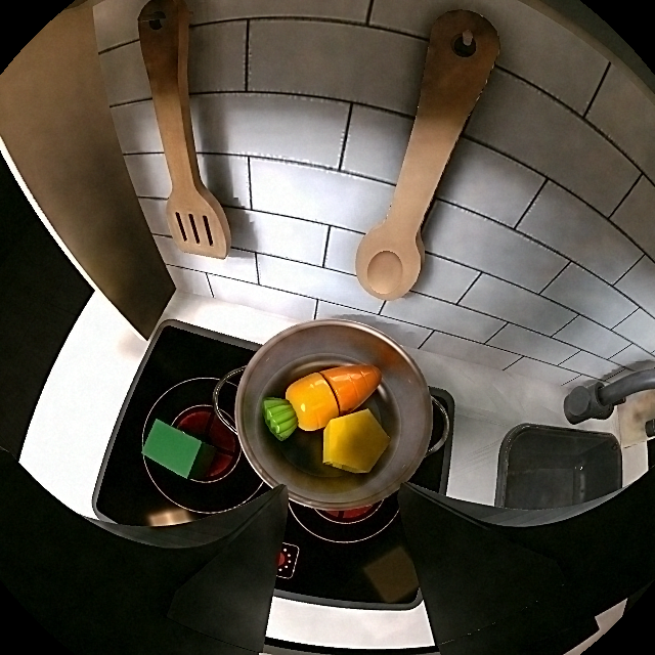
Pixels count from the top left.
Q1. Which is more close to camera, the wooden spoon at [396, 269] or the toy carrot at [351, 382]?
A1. The wooden spoon.

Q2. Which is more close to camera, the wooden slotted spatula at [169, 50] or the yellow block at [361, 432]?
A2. The wooden slotted spatula.

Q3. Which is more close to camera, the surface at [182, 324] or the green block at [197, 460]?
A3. The green block at [197, 460].

